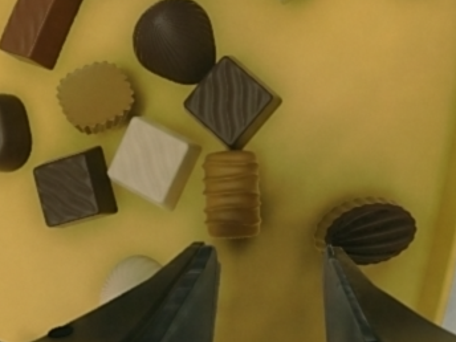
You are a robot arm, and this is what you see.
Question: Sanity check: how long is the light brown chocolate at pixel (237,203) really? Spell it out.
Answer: thirty millimetres

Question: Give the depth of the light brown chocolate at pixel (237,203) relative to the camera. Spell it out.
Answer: one hundred fifty-eight millimetres

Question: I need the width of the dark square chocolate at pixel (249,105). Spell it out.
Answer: twenty-seven millimetres

